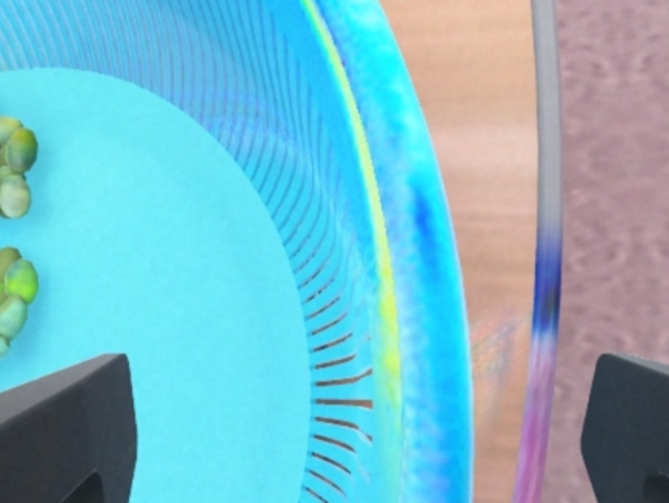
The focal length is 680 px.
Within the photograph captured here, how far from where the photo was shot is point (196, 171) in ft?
0.63

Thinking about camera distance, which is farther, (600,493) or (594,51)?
(594,51)

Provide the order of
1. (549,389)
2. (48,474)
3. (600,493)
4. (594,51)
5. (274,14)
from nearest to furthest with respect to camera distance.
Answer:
(48,474), (600,493), (274,14), (549,389), (594,51)

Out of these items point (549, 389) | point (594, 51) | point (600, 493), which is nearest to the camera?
point (600, 493)

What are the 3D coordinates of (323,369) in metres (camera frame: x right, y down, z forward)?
(-0.003, 0.027, 0.155)

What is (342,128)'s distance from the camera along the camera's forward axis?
0.314ft

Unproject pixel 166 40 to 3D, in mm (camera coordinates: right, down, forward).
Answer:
(-43, -54, 175)

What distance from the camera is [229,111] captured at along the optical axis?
17.2 centimetres

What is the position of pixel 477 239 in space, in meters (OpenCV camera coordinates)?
(0.035, -0.003, 0.171)

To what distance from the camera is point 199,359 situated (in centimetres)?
18.2

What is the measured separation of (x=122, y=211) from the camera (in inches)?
7.84

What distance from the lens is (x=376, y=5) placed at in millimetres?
89

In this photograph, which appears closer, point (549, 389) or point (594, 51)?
point (549, 389)

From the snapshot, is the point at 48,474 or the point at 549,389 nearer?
the point at 48,474

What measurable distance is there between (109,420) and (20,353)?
147mm

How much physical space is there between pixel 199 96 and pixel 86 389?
0.13 metres

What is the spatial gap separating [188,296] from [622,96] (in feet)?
2.79

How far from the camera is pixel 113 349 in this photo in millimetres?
190

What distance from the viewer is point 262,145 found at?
16.6 cm

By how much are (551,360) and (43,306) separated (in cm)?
14.4

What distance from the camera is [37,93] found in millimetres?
209

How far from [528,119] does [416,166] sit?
103mm

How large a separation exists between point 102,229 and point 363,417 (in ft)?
0.41
